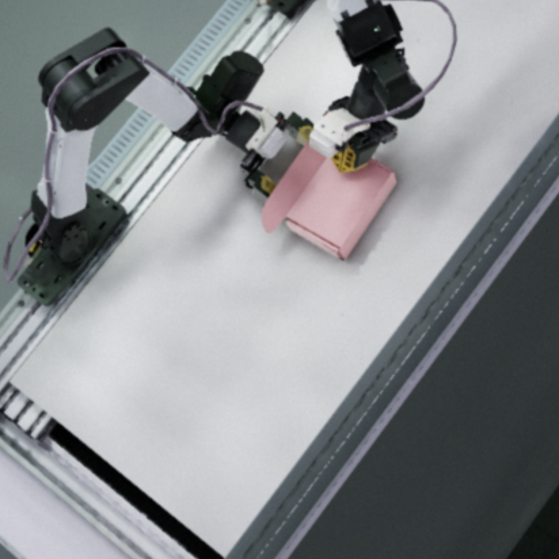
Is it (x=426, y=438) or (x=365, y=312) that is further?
(x=365, y=312)

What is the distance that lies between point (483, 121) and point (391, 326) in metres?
0.35

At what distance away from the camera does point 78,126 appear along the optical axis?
176.2cm

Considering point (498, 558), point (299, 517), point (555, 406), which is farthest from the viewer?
point (498, 558)

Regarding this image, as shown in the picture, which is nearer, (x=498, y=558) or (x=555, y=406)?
(x=555, y=406)

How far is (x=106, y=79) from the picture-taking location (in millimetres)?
1746

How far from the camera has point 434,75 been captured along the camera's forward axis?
81.78 inches

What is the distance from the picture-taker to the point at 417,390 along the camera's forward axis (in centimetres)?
96.8

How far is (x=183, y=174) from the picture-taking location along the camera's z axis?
2.11 metres

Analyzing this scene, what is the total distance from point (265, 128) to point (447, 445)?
2.946ft

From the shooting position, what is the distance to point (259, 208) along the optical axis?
6.767 feet

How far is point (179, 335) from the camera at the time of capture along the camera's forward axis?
2019mm

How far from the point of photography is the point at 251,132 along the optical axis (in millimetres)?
2015

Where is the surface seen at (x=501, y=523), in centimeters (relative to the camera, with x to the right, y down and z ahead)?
(27.5, 30.2, 166.6)

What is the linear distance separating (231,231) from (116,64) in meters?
0.38

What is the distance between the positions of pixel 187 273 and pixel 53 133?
13.92 inches

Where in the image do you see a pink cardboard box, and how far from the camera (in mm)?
[324,191], 2003 mm

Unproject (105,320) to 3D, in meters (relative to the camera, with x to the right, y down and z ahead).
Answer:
(-0.272, 0.065, 2.053)
